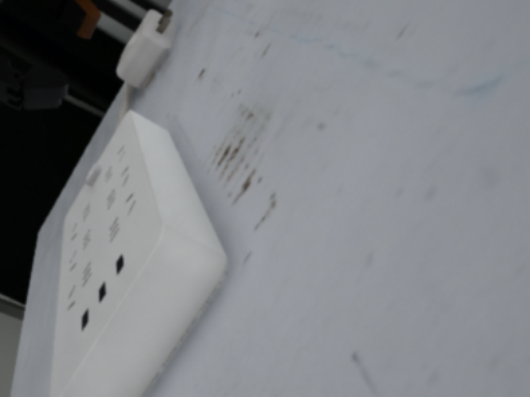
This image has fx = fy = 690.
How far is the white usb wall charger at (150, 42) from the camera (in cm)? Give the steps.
Actual size ≈ 7.0 cm
Edge pixels: (126, 81), (171, 10)
Apparent size = √((171 − 126)² + (81 − 10)²) = 84 px
Distance from the camera = focal length × actual size / apparent size = 690 × 7.0 / 84 = 57.5 cm
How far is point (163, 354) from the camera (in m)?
0.26
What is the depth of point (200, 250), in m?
0.25
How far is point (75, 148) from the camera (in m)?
2.24
